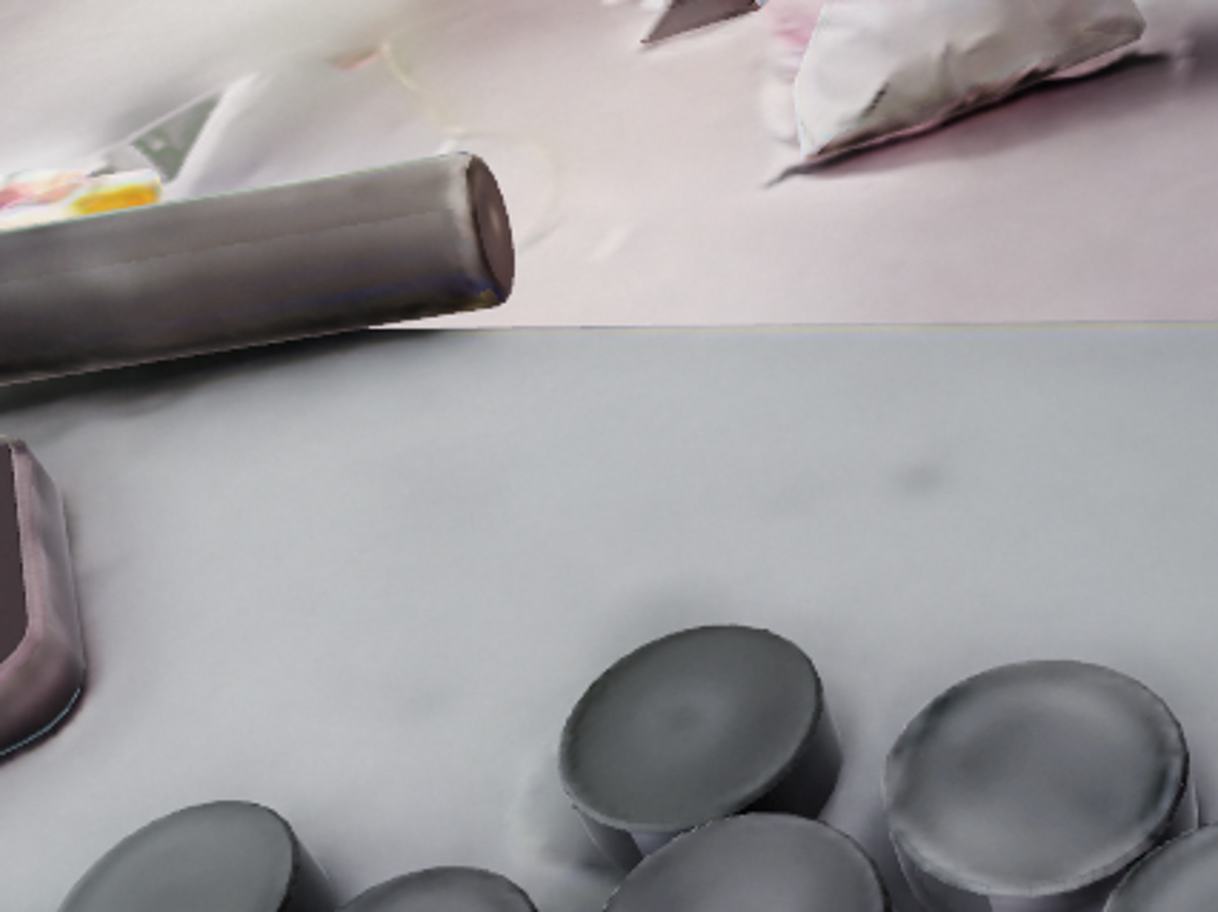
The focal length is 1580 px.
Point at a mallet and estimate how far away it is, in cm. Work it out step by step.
Position in the image: (181, 255)
Edges: (180, 197), (206, 351)
Span in pixels = √((206 − 180)² + (351 − 197)²) = 156 px
Real span ≈ 2.9 cm
Depth = focal length × real span / span in pixels = 1580 × 2.9 / 156 = 29.4 cm
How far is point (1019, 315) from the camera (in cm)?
149.3
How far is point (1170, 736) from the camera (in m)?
0.170
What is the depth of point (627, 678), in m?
0.199
